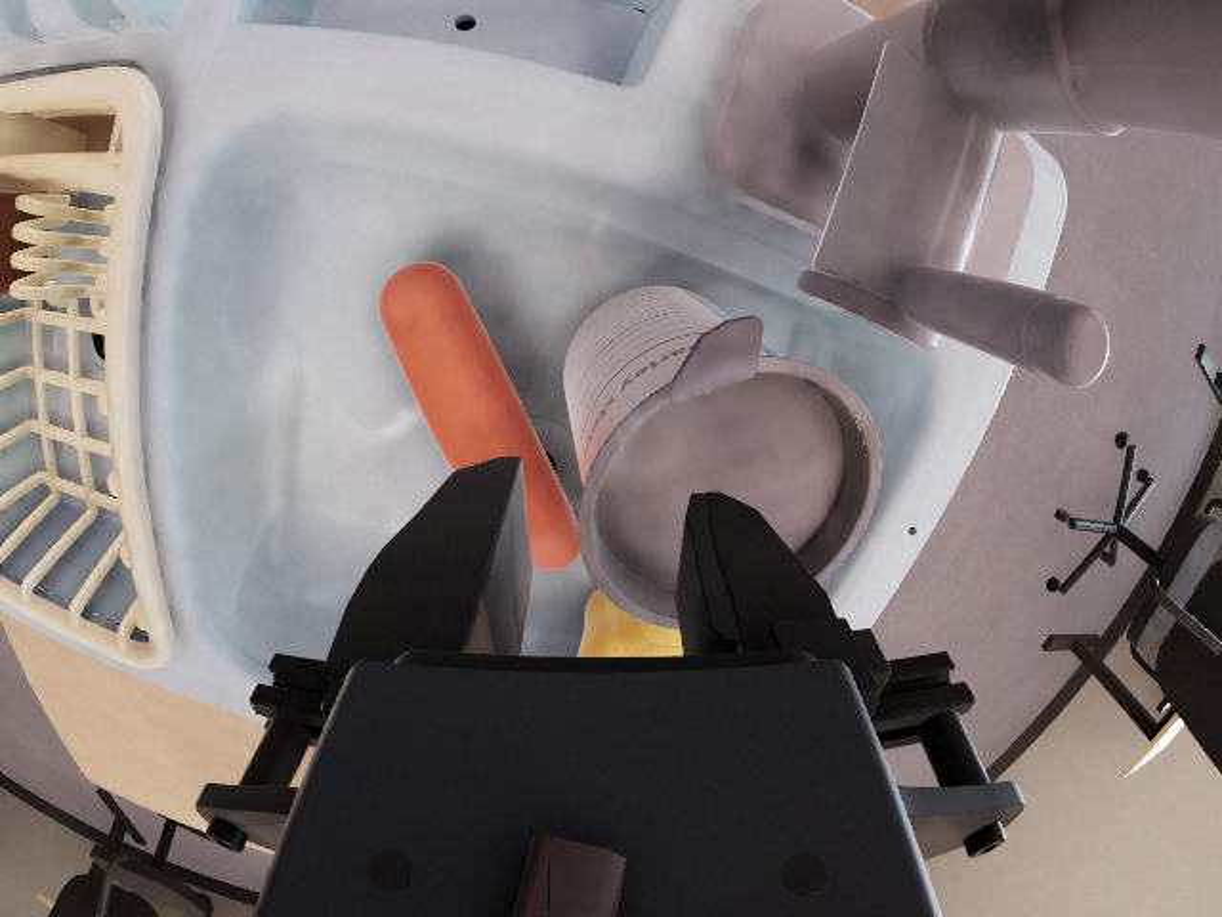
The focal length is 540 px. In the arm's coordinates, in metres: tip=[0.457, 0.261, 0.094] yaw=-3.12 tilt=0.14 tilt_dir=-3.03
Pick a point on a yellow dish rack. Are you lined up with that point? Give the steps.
Yellow dish rack: at (107, 127)
Spot straight below the gripper: (595, 508)
Offset right in the picture: about -0.146 m
Offset up in the picture: about 0.110 m
Picture right, in the arm's axes = (cos(yaw), sin(yaw)) = (cos(-3.12), sin(-3.12)) = (-1.000, -0.022)
Picture up, in the arm's axes = (-sin(yaw), cos(yaw)) = (0.022, -1.000)
Move = offset right * picture right + offset up * picture up = -0.146 * (-1.000, -0.022) + 0.110 * (0.022, -1.000) = (0.148, -0.107) m
Target = tip + move = (0.457, 0.261) + (0.148, -0.107) = (0.605, 0.154) m
Distance to move = sqrt(0.148^2 + (-0.107)^2) = 0.183 m
Lined up (within 0.02 m)? 0.183 >= 0.02, so no
